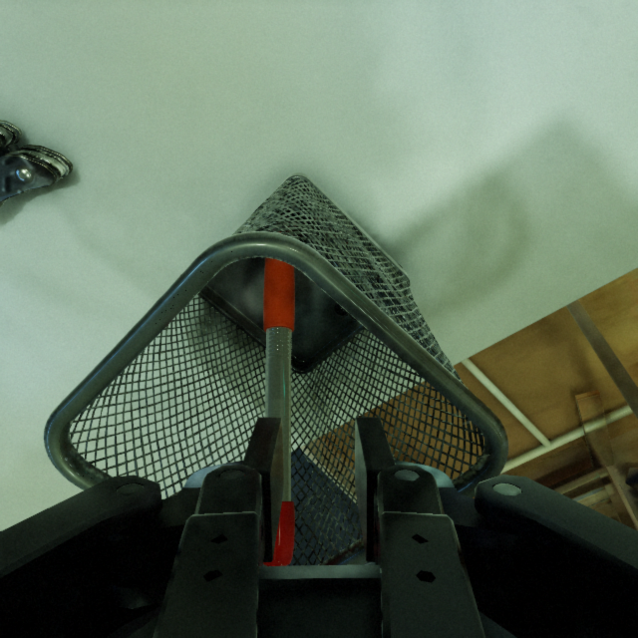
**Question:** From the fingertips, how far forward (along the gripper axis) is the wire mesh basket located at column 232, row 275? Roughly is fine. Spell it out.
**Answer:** Nine centimetres

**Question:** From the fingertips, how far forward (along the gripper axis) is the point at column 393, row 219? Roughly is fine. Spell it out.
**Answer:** Eight centimetres

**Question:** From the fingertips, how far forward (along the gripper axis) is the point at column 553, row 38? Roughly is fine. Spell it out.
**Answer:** Six centimetres

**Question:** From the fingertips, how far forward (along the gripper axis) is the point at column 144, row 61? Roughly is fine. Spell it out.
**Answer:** Six centimetres

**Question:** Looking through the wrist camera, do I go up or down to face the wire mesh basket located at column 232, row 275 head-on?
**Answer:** Up

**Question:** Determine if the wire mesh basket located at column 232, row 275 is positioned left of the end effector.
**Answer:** Yes

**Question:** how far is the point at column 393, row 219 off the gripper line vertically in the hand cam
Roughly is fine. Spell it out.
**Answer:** Seven centimetres up

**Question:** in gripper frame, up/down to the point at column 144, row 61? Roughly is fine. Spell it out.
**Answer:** Twelve centimetres up

